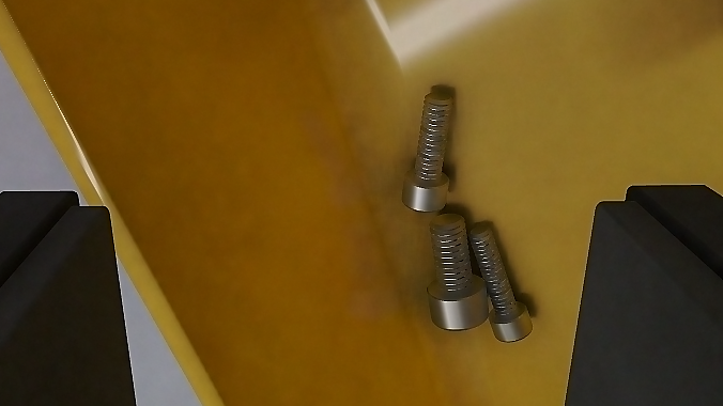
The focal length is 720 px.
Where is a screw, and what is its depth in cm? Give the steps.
Location: (424, 192)
Edges: (421, 212), (441, 91)
Size in the image = √((441 - 421)² + (212 - 91)²) = 123 px
Actual size ≈ 2.4 cm
Depth = focal length · actual size / size in the image = 720 · 2.4 / 123 = 14.0 cm
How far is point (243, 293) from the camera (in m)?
0.122
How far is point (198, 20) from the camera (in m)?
0.112
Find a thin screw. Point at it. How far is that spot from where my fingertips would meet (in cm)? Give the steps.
Where the fingertips would meet: at (350, 334), depth ≈ 6.7 cm
Thin screw: at (508, 326), depth ≈ 15.3 cm
Ahead = object depth - fingertip depth = 15.3 - 6.7 = 8.6 cm
Right of the fingertips ≈ 3.8 cm
Down from the fingertips ≈ 1.0 cm
Total distance = √(ahead² + right² + down²) = √(8.6² + 3.8² + 1.0²) = 9.5 cm
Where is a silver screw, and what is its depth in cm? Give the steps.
Location: (459, 286)
Edges: (445, 213), (462, 331)
Size in the image = √((462 - 445)² + (331 - 213)²) = 119 px
Actual size ≈ 2.5 cm
Depth = focal length · actual size / size in the image = 720 · 2.5 / 119 = 15.1 cm
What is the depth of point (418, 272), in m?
0.161
